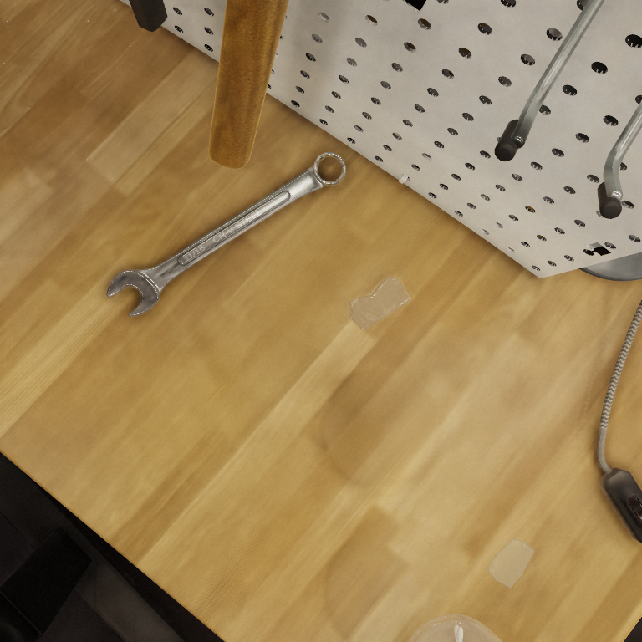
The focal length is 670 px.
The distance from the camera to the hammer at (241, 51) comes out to 13.0 inches.
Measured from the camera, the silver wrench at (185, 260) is 19.7 inches away.
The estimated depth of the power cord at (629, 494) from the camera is 21.0 inches.
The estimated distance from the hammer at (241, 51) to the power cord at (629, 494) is 17.4 inches.
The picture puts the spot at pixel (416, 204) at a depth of 21.2 inches.
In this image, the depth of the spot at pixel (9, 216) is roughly 19.3 inches.
